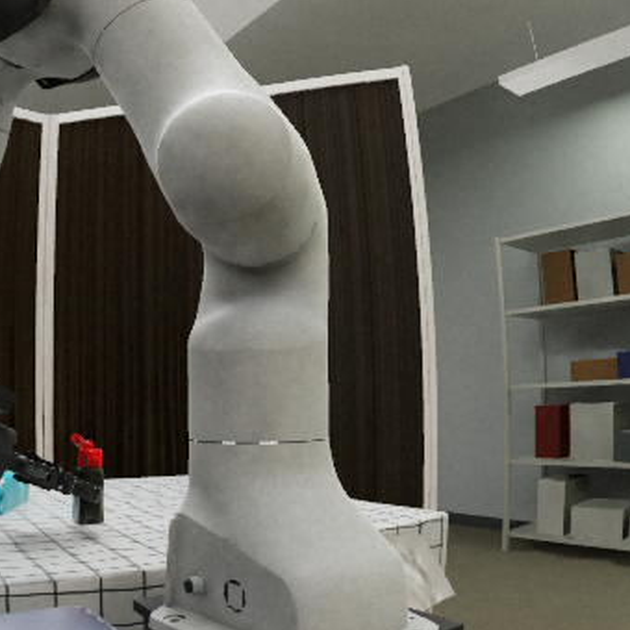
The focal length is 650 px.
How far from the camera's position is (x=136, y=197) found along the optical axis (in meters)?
1.73

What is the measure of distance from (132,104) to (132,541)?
50.7 cm

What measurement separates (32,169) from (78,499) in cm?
127.1

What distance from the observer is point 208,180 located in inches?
15.97

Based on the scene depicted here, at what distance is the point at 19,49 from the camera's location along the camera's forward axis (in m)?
0.56

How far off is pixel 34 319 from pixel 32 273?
131 mm

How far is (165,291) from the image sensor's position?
1693mm

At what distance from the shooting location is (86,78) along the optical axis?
0.67 m

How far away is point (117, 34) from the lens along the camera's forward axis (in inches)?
19.97

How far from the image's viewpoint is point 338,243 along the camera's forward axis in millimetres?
1644

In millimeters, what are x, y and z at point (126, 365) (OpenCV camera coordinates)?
(-495, 134, 1671)

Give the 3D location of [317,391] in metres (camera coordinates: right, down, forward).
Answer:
(0.002, 0.056, 0.482)

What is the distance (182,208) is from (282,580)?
0.25 m

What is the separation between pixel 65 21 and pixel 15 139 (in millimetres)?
1306

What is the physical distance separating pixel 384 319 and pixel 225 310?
1118mm

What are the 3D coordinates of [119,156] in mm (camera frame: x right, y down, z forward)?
(-537, -453, 1748)

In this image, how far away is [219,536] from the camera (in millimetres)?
426

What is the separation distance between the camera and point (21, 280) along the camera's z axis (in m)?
1.65
